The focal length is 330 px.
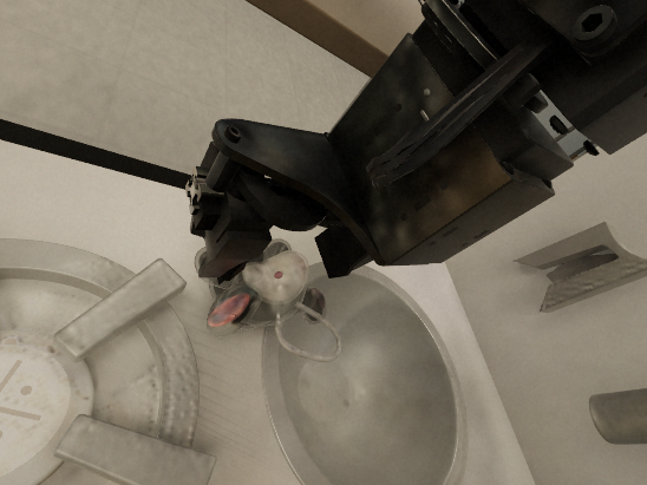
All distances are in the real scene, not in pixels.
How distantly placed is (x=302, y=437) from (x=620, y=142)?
0.216m

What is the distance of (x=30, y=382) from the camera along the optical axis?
0.106 meters

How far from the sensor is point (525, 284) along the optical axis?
10.61 inches

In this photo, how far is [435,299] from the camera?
29.1 centimetres

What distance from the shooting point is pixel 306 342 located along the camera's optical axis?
254 mm

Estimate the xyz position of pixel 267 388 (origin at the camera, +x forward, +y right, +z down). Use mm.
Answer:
(162, -28, 73)

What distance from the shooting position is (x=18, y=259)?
12.6 centimetres

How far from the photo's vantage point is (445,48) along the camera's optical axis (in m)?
0.073

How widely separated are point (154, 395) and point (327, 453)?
0.131m

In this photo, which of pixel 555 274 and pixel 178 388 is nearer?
pixel 178 388

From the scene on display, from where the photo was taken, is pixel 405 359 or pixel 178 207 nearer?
pixel 178 207

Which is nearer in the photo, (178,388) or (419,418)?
(178,388)

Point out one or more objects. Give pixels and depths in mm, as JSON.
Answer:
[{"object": "plush toy", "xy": [257, 287], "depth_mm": 136}]

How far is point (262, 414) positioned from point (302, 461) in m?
0.028

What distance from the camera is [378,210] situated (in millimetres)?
86

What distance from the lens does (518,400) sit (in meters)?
0.256

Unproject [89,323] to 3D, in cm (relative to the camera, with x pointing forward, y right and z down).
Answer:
(11.5, -8.4, 2.9)

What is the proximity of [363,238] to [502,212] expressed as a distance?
0.033 m
